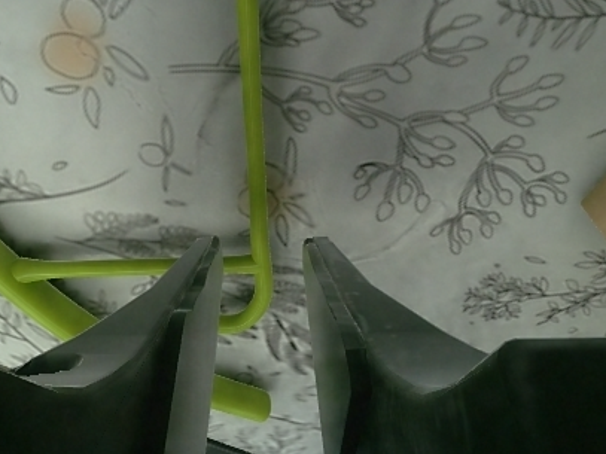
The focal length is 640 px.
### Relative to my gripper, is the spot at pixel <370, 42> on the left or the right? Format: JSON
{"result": "right"}

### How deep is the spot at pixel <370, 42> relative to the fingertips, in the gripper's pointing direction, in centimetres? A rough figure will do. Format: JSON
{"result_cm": 3}

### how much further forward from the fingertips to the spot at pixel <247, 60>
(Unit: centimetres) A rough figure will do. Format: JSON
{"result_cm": 2}

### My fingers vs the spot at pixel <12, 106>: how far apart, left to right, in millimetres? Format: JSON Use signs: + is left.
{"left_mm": 59}

